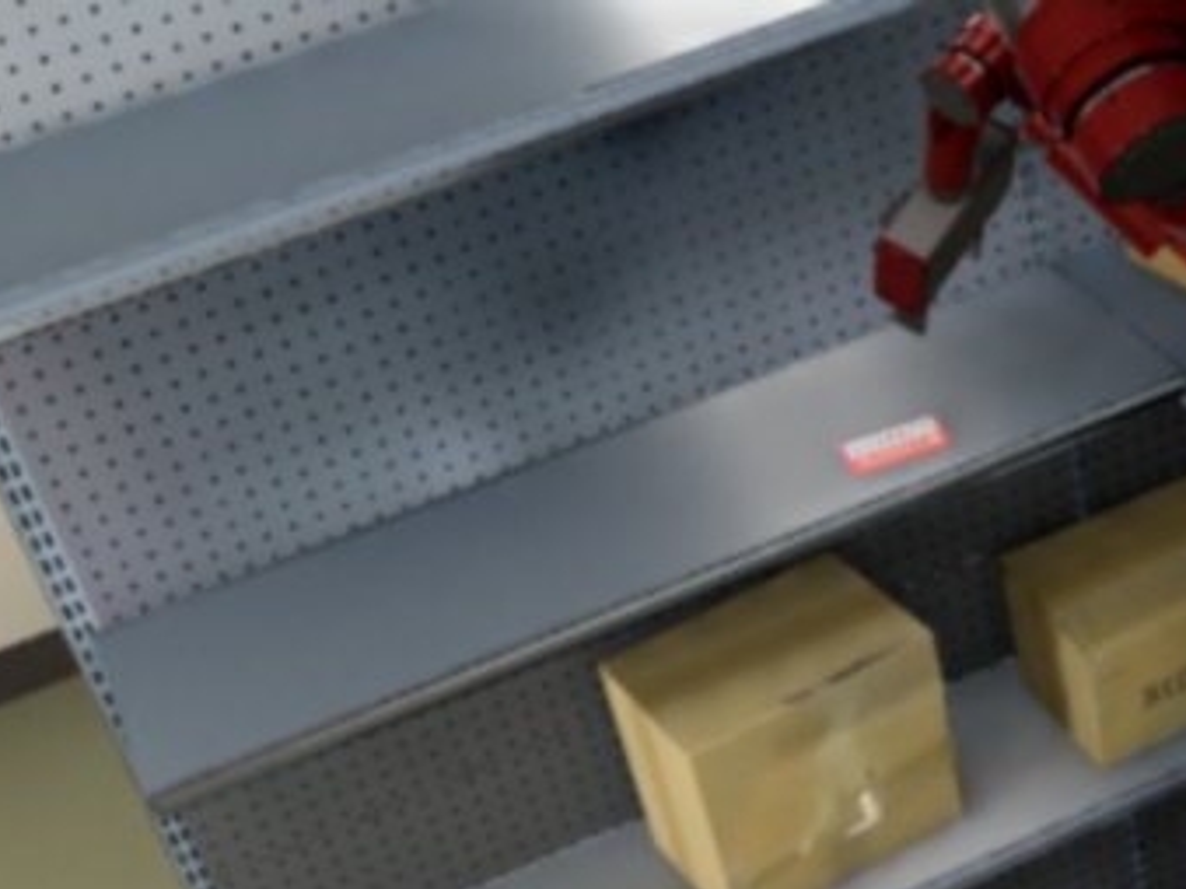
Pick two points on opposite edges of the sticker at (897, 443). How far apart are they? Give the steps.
Physical size ≈ 8.9 cm
Endpoints: (847, 460), (941, 430)
Size in pixels = √((941 - 847)² + (460 - 430)²) = 99 px
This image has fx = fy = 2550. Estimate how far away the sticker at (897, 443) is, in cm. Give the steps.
Distance from the camera = focal length × physical size / size in pixels = 2550 × 8.9 / 99 = 229.2 cm
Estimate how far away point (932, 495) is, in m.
2.234
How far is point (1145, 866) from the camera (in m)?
3.022
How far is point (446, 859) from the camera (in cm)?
256.2
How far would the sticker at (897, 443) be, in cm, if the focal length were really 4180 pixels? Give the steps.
Distance from the camera = focal length × physical size / size in pixels = 4180 × 8.9 / 99 = 375.8 cm
